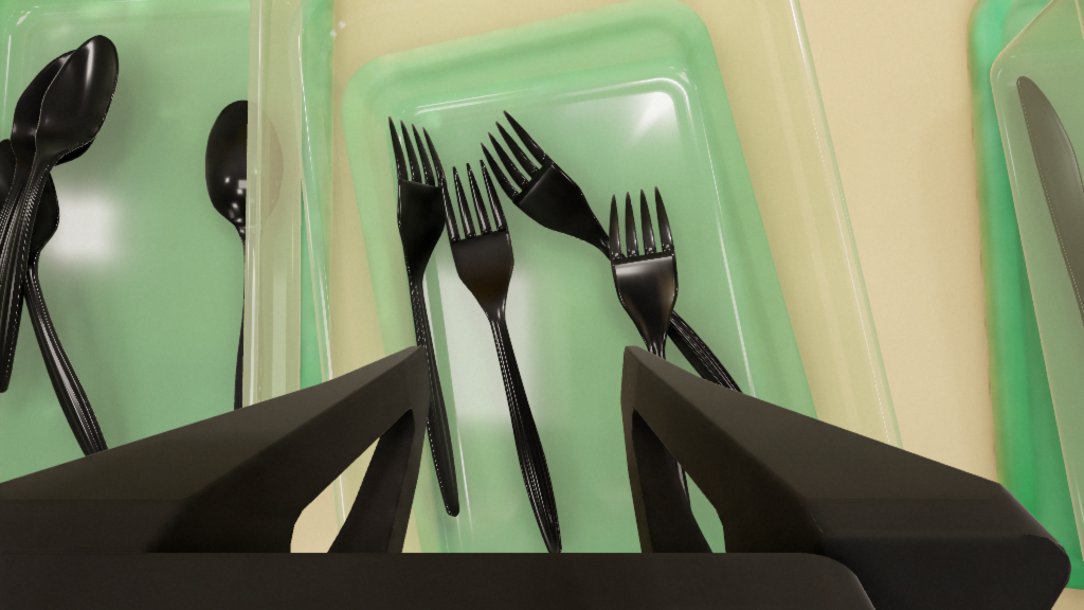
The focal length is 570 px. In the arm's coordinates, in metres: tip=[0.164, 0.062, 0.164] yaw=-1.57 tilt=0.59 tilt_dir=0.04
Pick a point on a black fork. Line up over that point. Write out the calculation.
Black fork: pixel (546, 207)
Going straight down, the gripper lands at: (538, 374)
Offset right in the image: about 0.004 m
Offset up in the image: about 0.062 m
Image right, in the arm's axes = (cos(yaw), sin(yaw)) = (cos(-1.57), sin(-1.57)) = (0.001, -1.000)
Image up, in the arm's axes = (-sin(yaw), cos(yaw)) = (1.000, 0.001)
Move = offset right * image right + offset up * image up = 0.004 * (0.001, -1.000) + 0.062 * (1.000, 0.001) = (0.062, -0.004) m
Goal = tip + move = (0.164, 0.062) + (0.062, -0.004) = (0.226, 0.058) m
Length of the move = sqrt(0.062^2 + (-0.004)^2) = 0.062 m
Lined up before moving (within 0.02 m)? 0.062 >= 0.02, so no
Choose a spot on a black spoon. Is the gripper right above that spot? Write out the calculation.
Black spoon: pixel (74, 100)
Going straight down, the gripper lands at: (538, 374)
Offset right in the image: about -0.184 m
Offset up in the image: about 0.108 m
Image right, in the arm's axes = (cos(yaw), sin(yaw)) = (cos(-1.57), sin(-1.57)) = (0.001, -1.000)
Image up, in the arm's axes = (-sin(yaw), cos(yaw)) = (1.000, 0.001)
Move = offset right * image right + offset up * image up = -0.184 * (0.001, -1.000) + 0.108 * (1.000, 0.001) = (0.108, 0.184) m
Goal = tip + move = (0.164, 0.062) + (0.108, 0.184) = (0.272, 0.246) m
Length of the move = sqrt(0.108^2 + 0.184^2) = 0.213 m
Lined up (within 0.02 m)? 0.213 >= 0.02, so no
